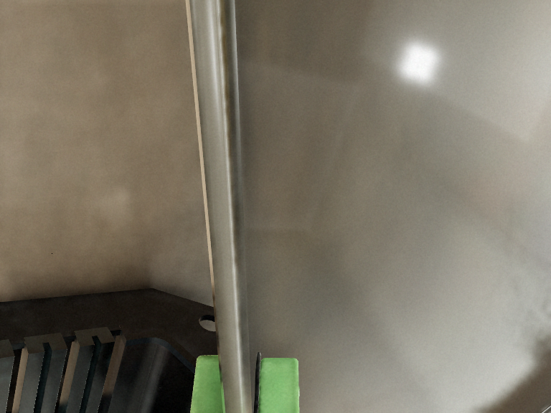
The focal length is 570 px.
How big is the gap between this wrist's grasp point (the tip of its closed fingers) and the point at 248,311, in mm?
16

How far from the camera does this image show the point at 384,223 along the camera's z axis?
0.136 meters

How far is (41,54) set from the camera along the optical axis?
0.160 meters

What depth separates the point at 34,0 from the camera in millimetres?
152

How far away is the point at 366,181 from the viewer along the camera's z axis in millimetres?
124

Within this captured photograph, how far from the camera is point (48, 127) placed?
0.562ft

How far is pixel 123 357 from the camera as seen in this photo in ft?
0.652

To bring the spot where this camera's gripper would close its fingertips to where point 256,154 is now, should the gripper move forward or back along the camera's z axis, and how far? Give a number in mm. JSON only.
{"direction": "back", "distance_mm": 18}

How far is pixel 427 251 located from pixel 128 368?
114 millimetres

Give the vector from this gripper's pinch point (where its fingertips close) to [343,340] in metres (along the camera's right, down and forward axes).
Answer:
(0.024, -0.003, 0.032)

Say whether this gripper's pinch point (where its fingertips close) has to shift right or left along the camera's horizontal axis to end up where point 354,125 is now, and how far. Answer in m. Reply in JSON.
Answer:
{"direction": "right", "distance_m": 0.021}

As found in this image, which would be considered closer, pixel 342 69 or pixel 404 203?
pixel 342 69

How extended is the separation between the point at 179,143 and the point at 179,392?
0.087 meters

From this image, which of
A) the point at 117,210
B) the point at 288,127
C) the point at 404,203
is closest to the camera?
the point at 288,127

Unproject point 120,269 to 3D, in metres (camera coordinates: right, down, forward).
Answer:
(-0.058, 0.024, 0.213)

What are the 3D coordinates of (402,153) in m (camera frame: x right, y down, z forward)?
(0.028, -0.012, 0.127)

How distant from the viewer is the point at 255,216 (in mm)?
110

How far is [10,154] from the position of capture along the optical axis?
0.169m

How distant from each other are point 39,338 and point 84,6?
0.103m

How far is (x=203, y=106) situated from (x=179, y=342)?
0.518 feet

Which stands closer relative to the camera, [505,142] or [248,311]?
[248,311]

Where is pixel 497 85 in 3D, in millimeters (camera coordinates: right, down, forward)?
(52, -28, 135)

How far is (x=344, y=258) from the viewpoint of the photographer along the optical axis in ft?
0.439

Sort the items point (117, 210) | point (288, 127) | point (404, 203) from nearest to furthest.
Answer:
point (288, 127)
point (404, 203)
point (117, 210)

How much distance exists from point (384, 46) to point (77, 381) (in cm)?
15.1

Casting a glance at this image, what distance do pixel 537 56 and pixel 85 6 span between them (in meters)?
0.119

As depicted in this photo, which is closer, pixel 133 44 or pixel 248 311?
pixel 248 311
